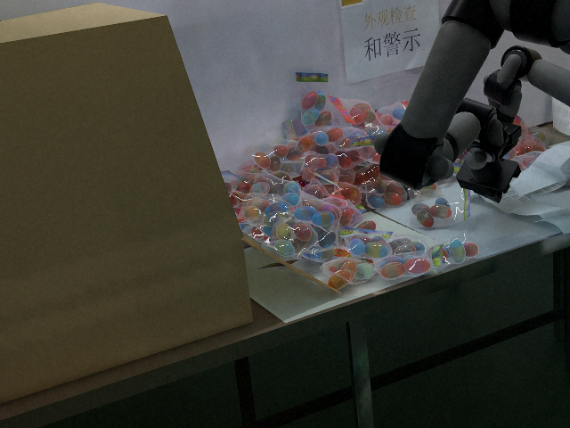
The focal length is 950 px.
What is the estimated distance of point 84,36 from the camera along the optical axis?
4.451ft

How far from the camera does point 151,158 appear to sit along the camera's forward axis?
1.443 metres

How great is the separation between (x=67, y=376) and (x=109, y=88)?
445 millimetres

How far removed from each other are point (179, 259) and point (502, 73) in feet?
2.413

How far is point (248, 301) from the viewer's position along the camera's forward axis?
5.186 ft

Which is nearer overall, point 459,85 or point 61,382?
point 459,85

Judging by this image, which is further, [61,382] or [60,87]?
[61,382]

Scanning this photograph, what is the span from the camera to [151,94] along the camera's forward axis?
55.98 inches

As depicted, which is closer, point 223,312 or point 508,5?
point 508,5

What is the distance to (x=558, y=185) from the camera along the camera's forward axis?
2.056 metres

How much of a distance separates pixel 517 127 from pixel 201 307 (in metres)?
0.689

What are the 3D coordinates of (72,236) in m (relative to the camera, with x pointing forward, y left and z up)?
(1.410, 0.316, -0.034)

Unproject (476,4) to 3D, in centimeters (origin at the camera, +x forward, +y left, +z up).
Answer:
(133.5, -27.0, 29.5)

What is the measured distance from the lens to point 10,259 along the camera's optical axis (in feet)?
4.506

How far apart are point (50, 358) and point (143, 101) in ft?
1.355

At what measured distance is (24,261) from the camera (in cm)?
138.4

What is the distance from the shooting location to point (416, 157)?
1.340 meters
